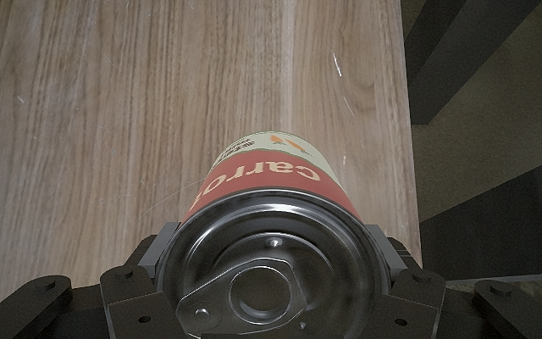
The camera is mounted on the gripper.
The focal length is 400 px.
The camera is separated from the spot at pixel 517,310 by 95mm.
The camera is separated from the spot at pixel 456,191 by 1247mm.
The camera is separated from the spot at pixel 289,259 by 114mm.
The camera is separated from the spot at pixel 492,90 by 1349mm.
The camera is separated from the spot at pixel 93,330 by 104mm.
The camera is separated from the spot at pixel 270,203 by 109mm.
